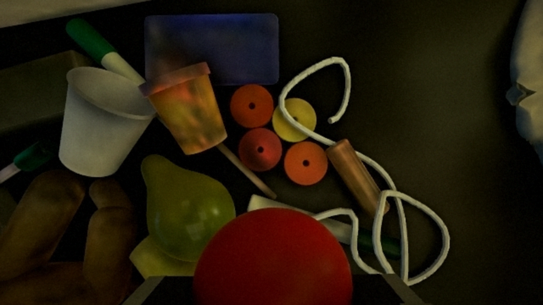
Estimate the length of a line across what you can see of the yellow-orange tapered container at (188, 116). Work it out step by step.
True size ≈ 5.5 cm
Edge pixels: (171, 72), (202, 151)
Size in pixels = √((202 − 171)² + (151 − 72)²) = 85 px
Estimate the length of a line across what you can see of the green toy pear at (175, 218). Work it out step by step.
True size ≈ 5.6 cm
Edge pixels: (162, 251), (196, 172)
Size in pixels = √((196 − 162)² + (251 − 172)²) = 86 px
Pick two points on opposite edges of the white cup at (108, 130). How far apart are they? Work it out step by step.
True size ≈ 7.8 cm
Edge pixels: (104, 176), (114, 72)
Size in pixels = √((114 − 104)² + (176 − 72)²) = 104 px
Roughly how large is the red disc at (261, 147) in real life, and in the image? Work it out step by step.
True size ≈ 3.6 cm
Edge pixels: (244, 165), (275, 133)
Size in pixels = √((275 − 244)² + (165 − 133)²) = 45 px
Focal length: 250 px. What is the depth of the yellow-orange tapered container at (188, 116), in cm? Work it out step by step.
Depth = focal length × true size ÷ size in pixels = 250 × 5.5 ÷ 85 = 16.2 cm
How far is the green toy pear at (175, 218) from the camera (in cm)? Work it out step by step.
Depth = focal length × true size ÷ size in pixels = 250 × 5.6 ÷ 86 = 16.3 cm
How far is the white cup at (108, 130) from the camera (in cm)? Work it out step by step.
Depth = focal length × true size ÷ size in pixels = 250 × 7.8 ÷ 104 = 18.8 cm
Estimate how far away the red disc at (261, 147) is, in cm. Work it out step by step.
Depth = focal length × true size ÷ size in pixels = 250 × 3.6 ÷ 45 = 20.0 cm
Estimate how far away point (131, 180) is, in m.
0.217
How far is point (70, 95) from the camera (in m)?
0.152
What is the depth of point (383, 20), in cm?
21.1
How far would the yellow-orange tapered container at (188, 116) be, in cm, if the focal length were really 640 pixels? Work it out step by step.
Depth = focal length × true size ÷ size in pixels = 640 × 5.5 ÷ 85 = 41.4 cm
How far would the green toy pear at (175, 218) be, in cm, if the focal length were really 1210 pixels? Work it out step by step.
Depth = focal length × true size ÷ size in pixels = 1210 × 5.6 ÷ 86 = 78.8 cm
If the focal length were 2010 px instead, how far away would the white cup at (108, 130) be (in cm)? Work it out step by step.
Depth = focal length × true size ÷ size in pixels = 2010 × 7.8 ÷ 104 = 150.8 cm
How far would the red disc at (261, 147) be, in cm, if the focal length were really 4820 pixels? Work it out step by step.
Depth = focal length × true size ÷ size in pixels = 4820 × 3.6 ÷ 45 = 385.6 cm
